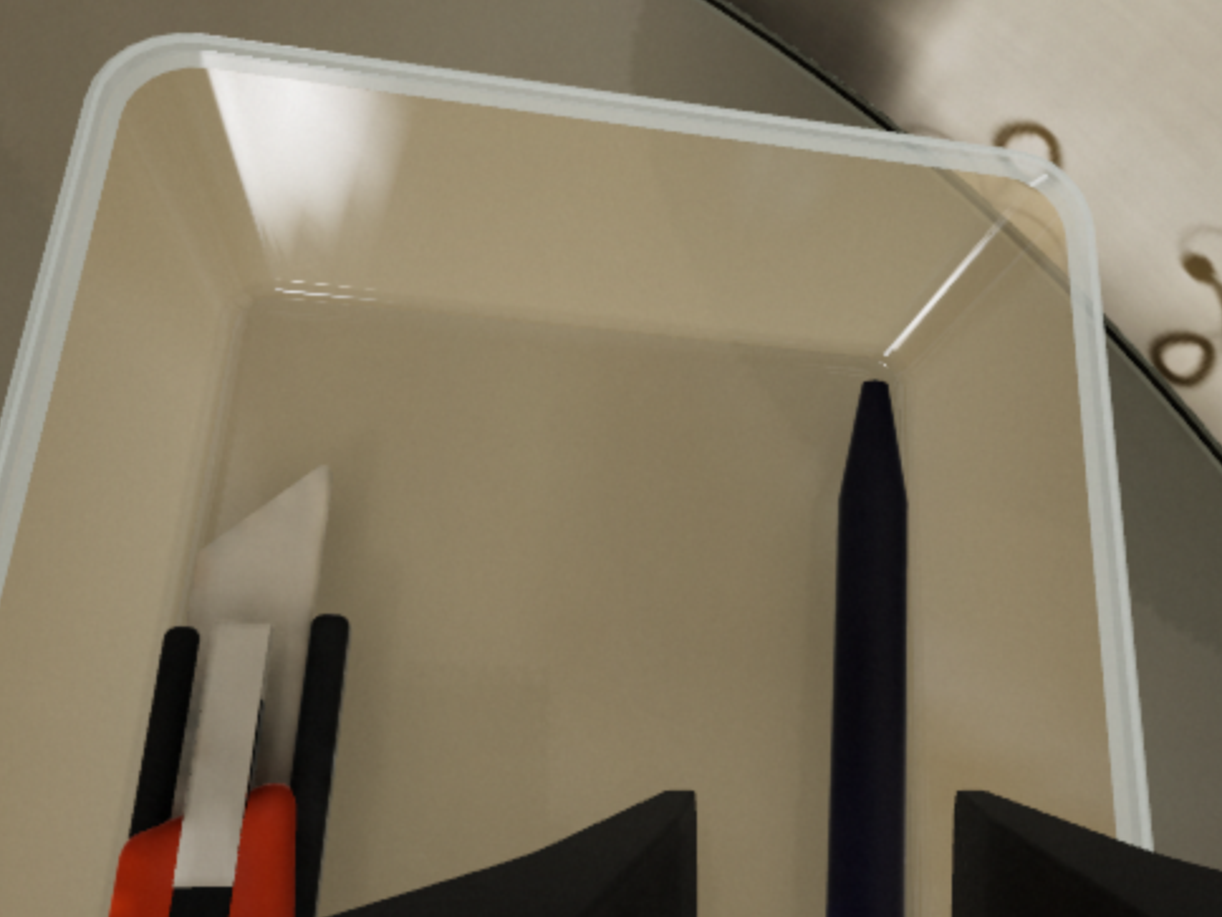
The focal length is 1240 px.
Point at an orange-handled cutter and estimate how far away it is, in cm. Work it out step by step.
Location: (228, 711)
Edges: (154, 697), (340, 728)
Span in pixels = √((340 - 154)² + (728 - 697)²) = 189 px
Physical span ≈ 2.1 cm
Distance = focal length · physical span / span in pixels = 1240 · 2.1 / 189 = 13.8 cm
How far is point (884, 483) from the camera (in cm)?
17.3
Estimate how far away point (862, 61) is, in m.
0.216
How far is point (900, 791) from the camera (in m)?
0.158
